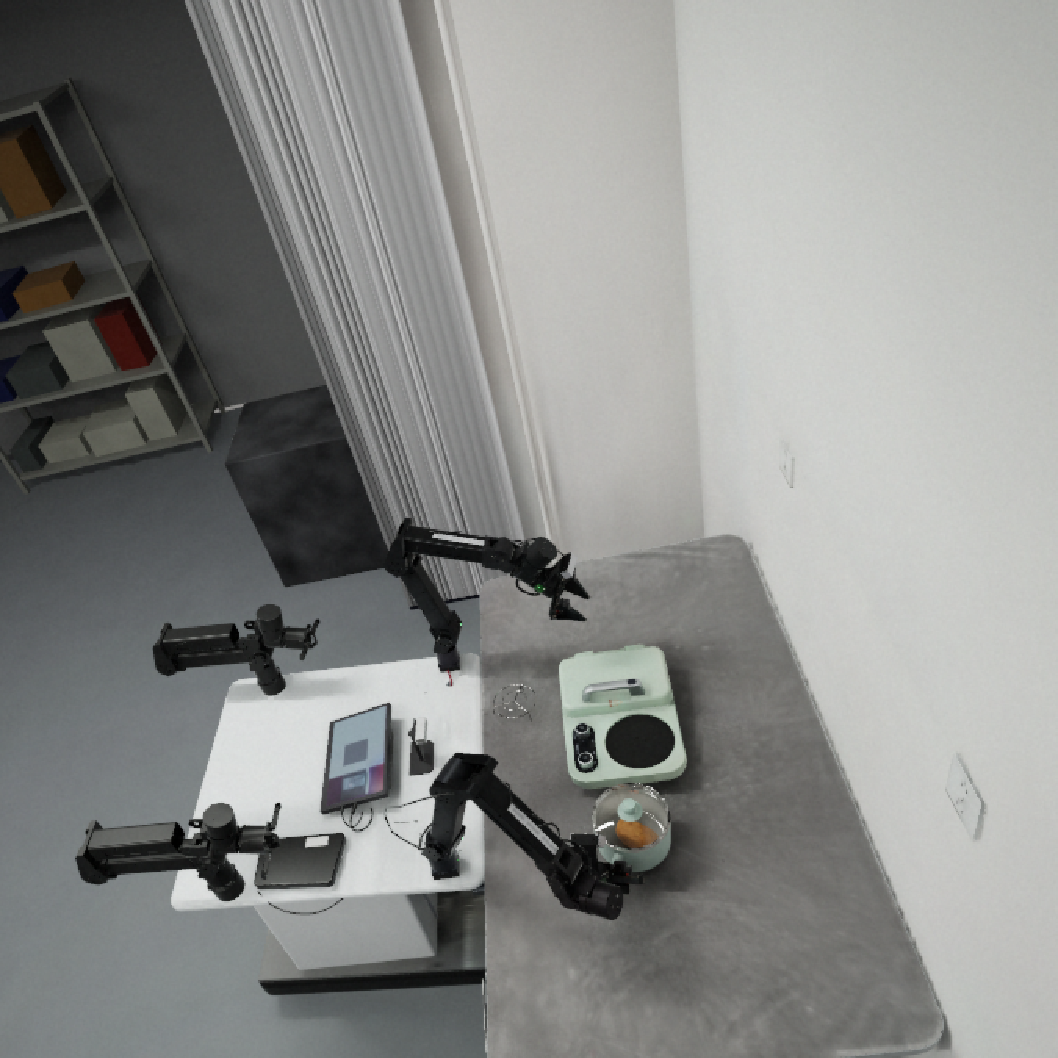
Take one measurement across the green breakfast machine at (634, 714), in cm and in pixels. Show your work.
Real size ≈ 25.9 cm
Edge pixels: (563, 723), (675, 709)
Size in the image = sqrt((675 - 563)^2 + (723 - 709)^2) = 113 px
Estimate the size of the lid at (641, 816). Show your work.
Real size ≈ 15.6 cm
Edge pixels: (591, 816), (669, 816)
Size in the image = 669 - 591 = 78 px
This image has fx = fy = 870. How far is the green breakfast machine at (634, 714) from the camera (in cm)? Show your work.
Distance from the camera = focal length * real size / size in the image = 870 * 25.9 / 113 = 199.4 cm
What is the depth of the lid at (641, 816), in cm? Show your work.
Distance from the camera = focal length * real size / size in the image = 870 * 15.6 / 78 = 174.0 cm
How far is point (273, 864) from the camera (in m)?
1.968
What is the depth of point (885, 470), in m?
1.311
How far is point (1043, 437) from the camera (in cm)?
86.4
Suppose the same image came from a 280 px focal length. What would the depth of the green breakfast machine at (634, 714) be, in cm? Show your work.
Distance from the camera = focal length * real size / size in the image = 280 * 25.9 / 113 = 64.2 cm
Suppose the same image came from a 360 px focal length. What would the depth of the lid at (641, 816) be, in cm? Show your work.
Distance from the camera = focal length * real size / size in the image = 360 * 15.6 / 78 = 72.0 cm
